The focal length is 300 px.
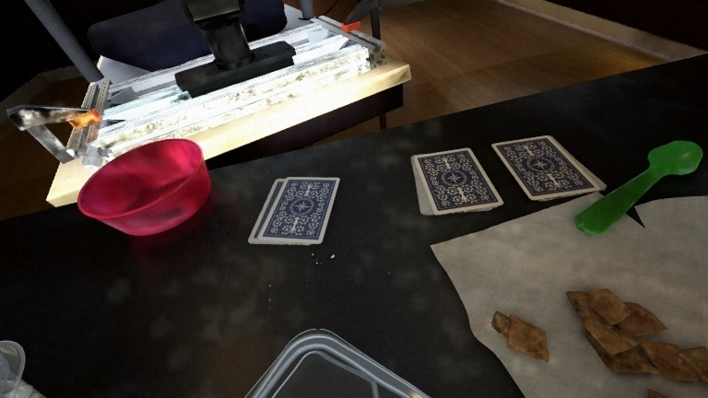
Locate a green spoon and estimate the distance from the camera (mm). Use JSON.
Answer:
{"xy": [606, 216], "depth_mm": 238}

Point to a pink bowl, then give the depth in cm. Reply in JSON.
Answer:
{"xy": [178, 179], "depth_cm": 36.0}

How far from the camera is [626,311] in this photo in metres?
0.188

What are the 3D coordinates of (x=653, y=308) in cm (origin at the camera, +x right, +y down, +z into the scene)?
(19.4, 7.1, 19.2)

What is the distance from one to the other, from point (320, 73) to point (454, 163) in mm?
309

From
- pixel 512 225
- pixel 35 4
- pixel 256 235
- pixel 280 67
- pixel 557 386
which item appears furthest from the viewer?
pixel 35 4

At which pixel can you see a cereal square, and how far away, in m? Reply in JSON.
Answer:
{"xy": [496, 322], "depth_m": 0.195}

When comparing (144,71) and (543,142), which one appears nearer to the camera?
(543,142)

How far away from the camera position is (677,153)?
0.279m

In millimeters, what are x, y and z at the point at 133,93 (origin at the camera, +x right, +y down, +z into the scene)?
(-414, -198, 554)

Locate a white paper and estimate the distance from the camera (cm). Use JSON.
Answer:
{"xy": [536, 285], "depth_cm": 21.2}

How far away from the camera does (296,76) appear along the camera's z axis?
0.487m

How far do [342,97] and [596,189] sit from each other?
384 mm

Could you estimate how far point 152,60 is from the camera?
57.7cm

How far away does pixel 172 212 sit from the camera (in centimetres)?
28.3

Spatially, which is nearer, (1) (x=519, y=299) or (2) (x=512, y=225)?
(1) (x=519, y=299)

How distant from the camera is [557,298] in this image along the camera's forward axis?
204mm

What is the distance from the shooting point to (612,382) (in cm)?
16.8

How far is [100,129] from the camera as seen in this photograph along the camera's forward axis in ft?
1.412

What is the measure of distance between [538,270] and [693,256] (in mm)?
108

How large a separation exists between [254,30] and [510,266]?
28.56 inches
